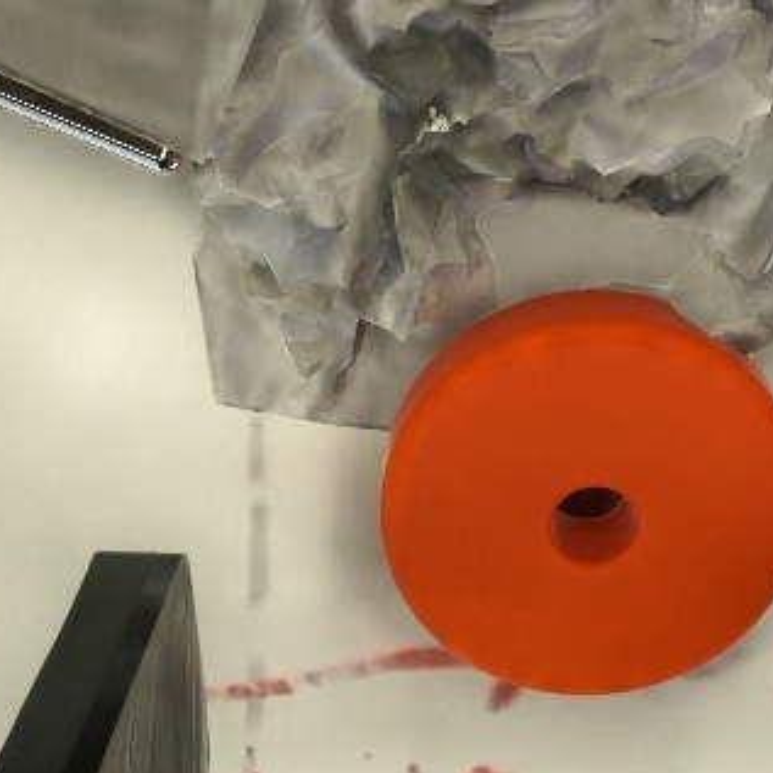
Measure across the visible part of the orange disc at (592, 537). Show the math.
Actual span ≈ 3.8 cm
Edges: (592, 290), (592, 694)
Span in pixels = 694 − 290 = 404 px
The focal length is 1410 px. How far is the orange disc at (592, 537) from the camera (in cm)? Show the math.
Depth = focal length × actual span ÷ span in pixels = 1410 × 3.8 ÷ 404 = 13.3 cm
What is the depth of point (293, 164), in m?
0.110
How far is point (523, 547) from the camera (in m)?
0.123
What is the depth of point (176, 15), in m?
0.102
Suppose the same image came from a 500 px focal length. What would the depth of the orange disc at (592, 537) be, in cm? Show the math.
Depth = focal length × actual span ÷ span in pixels = 500 × 3.8 ÷ 404 = 4.7 cm
